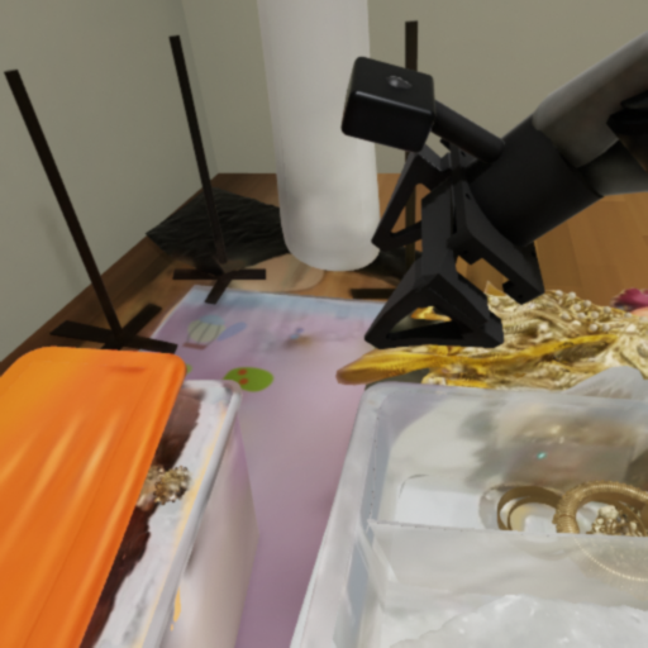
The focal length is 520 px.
The gold bangle seen at [635, 498] and the black stand seen at [124, 336] are 133.8 cm apart.
The black stand seen at [124, 336] and the gold bangle seen at [635, 498] differ in depth, and the closer of them is the gold bangle.
The distance between the lens and point [25, 437] is 68.5 cm.
Given point [144, 442] and point [463, 233], the farther one from the lens is point [144, 442].
The distance from the camera to point [225, 628] comes out to 74.0 cm.
In this photo, of point [5, 396] and point [561, 338], the more distant one is point [5, 396].
Point [144, 442] lies at a distance from point [463, 233] of about 53.1 cm.
